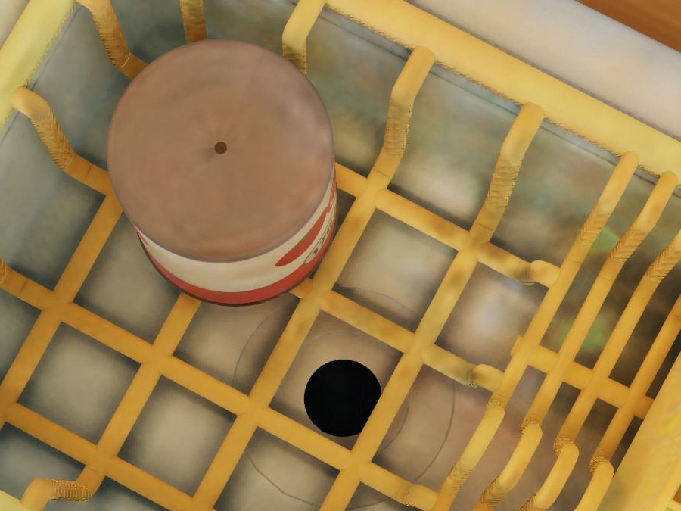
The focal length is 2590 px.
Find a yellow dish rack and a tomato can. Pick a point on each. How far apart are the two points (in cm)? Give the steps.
Yellow dish rack: at (644, 488), depth ≈ 52.1 cm
Tomato can: at (178, 169), depth ≈ 51.5 cm
Difference across the image ≈ 11.3 cm
Depth difference = 52.1 - 51.5 = 0.6 cm
Distance = sqrt(difference across the image^2 + depth difference^2) = sqrt(11.3^2 + 0.6^2) = 11.3 cm
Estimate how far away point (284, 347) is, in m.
0.568
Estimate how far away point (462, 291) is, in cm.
57.7
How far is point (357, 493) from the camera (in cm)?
57.1
